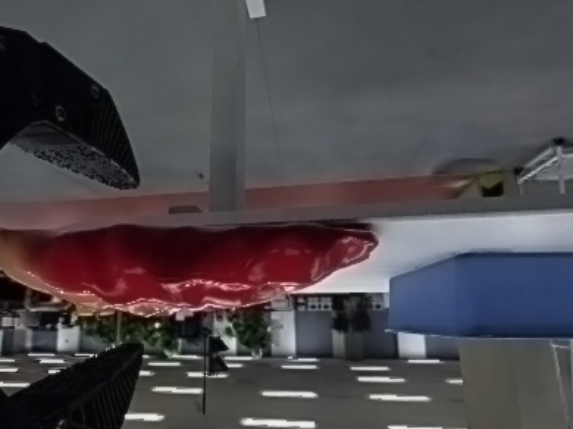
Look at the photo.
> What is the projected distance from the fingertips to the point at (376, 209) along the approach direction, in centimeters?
Approximately 6.5cm
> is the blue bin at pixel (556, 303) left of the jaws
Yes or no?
No
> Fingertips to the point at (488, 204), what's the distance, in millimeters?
Approximately 210mm
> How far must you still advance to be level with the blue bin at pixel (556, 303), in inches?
Approximately 6.0in
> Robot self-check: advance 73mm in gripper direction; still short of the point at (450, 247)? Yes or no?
Yes
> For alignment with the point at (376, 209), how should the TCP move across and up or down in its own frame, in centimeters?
Right 13.1cm, up 3.7cm
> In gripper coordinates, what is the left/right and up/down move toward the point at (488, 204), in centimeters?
Right 19.7cm, up 3.7cm
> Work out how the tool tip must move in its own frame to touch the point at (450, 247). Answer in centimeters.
Right 19.9cm, up 1.4cm, forward 14.0cm
